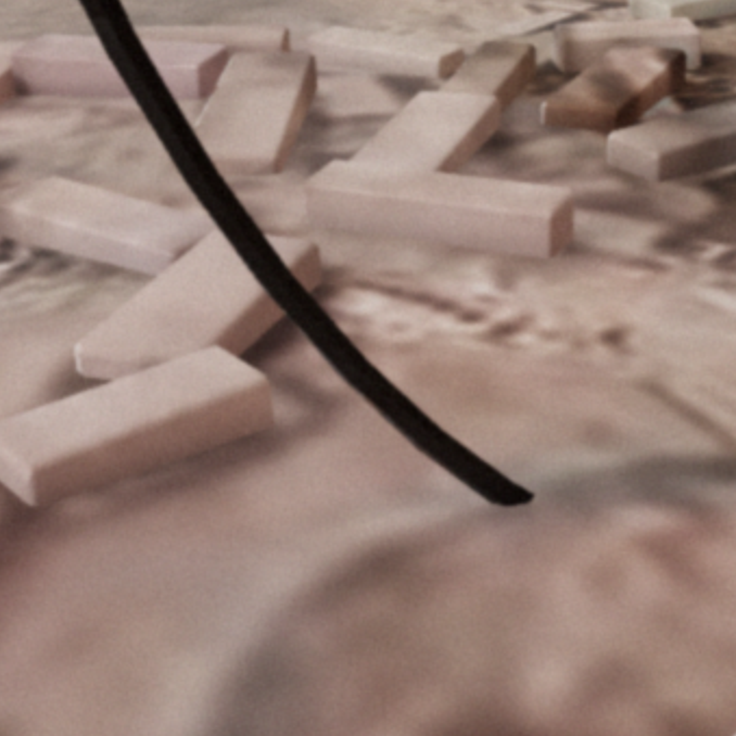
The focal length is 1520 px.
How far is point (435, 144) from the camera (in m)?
0.496
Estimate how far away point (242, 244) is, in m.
0.252
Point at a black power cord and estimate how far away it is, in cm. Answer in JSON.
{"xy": [185, 153], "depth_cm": 23.9}
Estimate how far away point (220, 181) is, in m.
0.245
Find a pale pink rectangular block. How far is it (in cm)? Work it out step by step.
Position in the image: (454, 220)
Endpoints: (304, 192), (572, 225)
Apparent size = sqrt((572 - 304)**2 + (225 - 192)**2) = 270 px
Actual size ~ 7.9 cm
Distance from the camera = focal length * actual size / apparent size = 1520 * 7.9 / 270 = 44.5 cm
